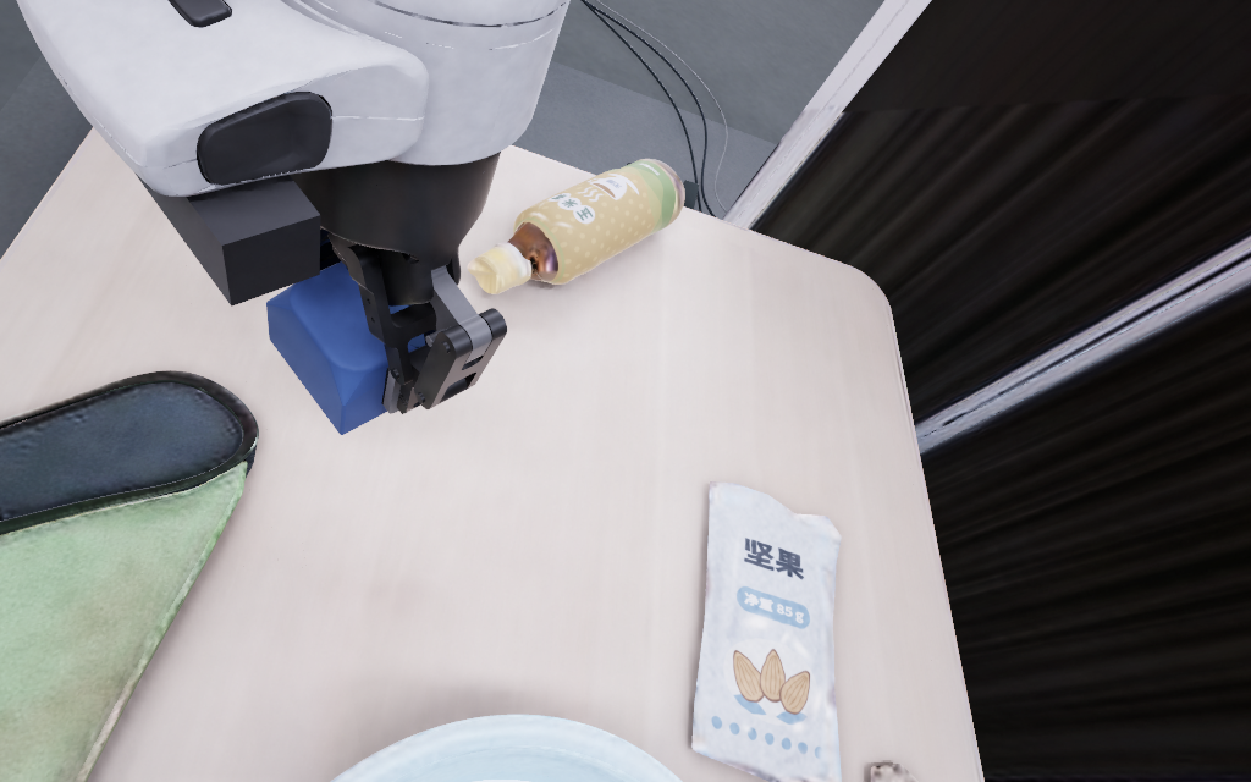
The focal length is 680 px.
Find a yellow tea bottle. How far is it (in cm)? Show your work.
Position in the image: (590, 211)
Endpoints: (579, 183), (617, 254)
Size in the image = √((617 − 579)² + (254 − 183)²) = 81 px
Real size ≈ 6.5 cm
Distance = focal length × real size / size in the image = 680 × 6.5 / 81 = 54.6 cm
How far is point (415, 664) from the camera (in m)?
0.391
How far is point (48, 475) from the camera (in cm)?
36.0
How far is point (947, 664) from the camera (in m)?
0.536
